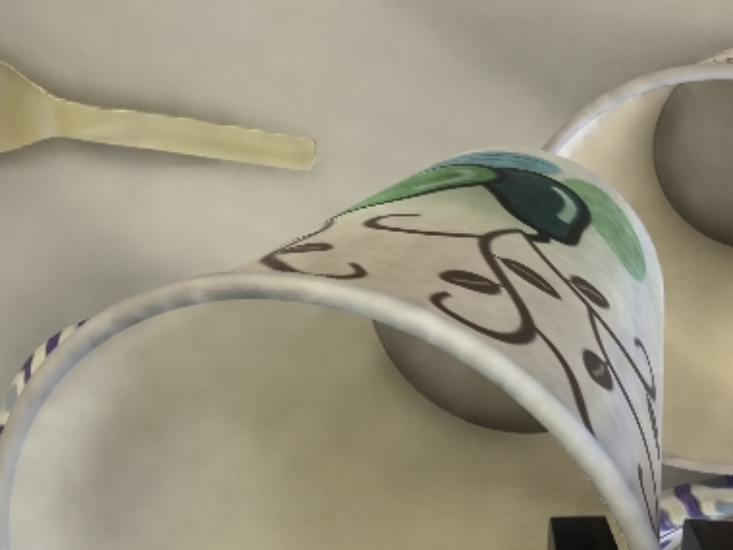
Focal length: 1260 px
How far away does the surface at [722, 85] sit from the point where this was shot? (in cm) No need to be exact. 35 cm.
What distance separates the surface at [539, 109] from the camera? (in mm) 374 mm.
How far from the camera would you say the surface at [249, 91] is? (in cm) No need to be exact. 41 cm.
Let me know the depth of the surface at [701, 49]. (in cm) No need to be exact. 35 cm.
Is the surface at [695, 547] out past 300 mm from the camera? No.
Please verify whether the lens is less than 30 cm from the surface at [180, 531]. Yes.
